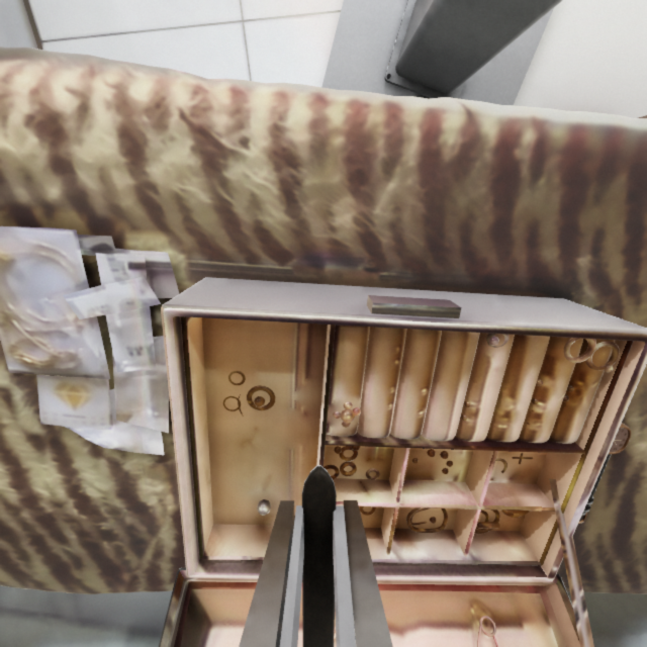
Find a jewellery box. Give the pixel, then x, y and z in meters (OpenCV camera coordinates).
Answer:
(409, 615), at (0.045, 0.152, 0.172)

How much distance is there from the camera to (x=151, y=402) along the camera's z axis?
19.2 centimetres

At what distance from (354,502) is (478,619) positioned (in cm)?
14.9

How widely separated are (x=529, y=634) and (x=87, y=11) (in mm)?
1294

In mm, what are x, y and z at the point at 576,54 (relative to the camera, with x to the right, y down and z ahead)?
(646, -688, 838)

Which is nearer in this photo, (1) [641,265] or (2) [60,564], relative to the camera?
(1) [641,265]

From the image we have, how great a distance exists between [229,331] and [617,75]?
49.31 inches

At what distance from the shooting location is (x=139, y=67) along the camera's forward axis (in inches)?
5.71

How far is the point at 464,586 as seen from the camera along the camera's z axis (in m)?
0.19

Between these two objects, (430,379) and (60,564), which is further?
(60,564)

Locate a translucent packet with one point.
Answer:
(129, 345)

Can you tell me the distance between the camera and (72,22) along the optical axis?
0.80 meters

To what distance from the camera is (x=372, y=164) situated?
0.515ft

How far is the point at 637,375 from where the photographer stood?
0.455 ft

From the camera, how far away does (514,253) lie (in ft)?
0.57

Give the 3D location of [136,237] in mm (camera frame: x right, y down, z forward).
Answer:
(-95, -44, 168)

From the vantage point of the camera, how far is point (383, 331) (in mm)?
137

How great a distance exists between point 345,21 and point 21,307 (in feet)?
3.16

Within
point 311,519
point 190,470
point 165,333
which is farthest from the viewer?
point 190,470
